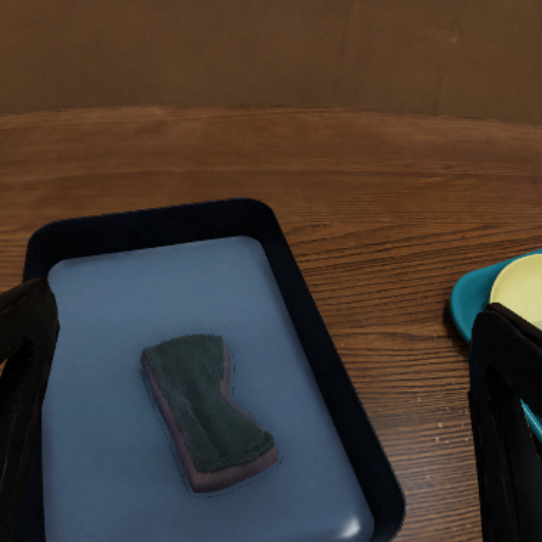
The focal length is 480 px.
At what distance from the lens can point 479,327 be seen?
0.304 ft

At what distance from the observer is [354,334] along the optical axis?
329 millimetres

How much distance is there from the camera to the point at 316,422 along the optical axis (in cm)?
26.7

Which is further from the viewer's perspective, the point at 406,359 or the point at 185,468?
the point at 406,359

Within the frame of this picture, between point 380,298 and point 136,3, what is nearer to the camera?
point 380,298

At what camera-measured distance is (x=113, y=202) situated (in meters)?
0.423

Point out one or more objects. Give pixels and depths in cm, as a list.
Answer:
- dark green sponge (208, 412): 24.7 cm

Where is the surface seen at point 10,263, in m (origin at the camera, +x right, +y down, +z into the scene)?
(-0.217, -0.004, 0.356)

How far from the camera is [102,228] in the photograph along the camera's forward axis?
344 mm

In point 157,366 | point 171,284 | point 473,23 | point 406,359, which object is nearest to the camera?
point 157,366

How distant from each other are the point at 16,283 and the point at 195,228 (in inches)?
5.99

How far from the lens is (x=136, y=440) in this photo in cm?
25.0

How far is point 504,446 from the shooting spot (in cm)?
8.2

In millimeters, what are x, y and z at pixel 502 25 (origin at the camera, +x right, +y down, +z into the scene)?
(315, -329, 529)

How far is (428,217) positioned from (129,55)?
41.3cm

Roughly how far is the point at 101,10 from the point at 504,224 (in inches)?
20.70

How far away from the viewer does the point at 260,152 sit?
0.502 metres

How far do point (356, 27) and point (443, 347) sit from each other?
41.5cm
